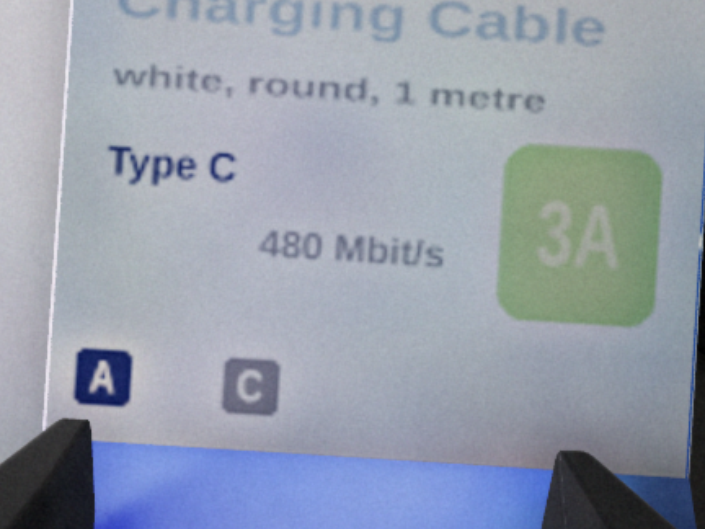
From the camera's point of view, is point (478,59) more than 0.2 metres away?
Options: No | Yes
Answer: No
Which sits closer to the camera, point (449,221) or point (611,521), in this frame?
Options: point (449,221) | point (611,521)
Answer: point (611,521)
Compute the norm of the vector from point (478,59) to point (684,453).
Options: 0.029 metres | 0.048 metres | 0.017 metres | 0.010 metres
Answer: 0.048 metres
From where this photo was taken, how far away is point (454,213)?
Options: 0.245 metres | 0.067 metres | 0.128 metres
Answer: 0.128 metres
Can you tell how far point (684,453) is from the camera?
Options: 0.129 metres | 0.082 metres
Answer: 0.129 metres
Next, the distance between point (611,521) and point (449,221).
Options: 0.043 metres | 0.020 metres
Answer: 0.043 metres
